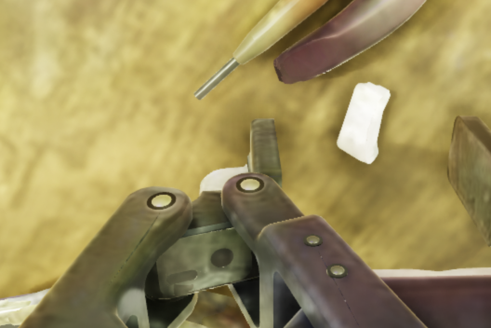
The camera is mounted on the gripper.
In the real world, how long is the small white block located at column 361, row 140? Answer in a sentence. The estimated length of the small white block located at column 361, row 140 is 2.2 centimeters.
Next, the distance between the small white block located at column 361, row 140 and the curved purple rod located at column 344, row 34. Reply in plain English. Straight-line distance, the small white block located at column 361, row 140 to the curved purple rod located at column 344, row 34: 3.6 centimeters.
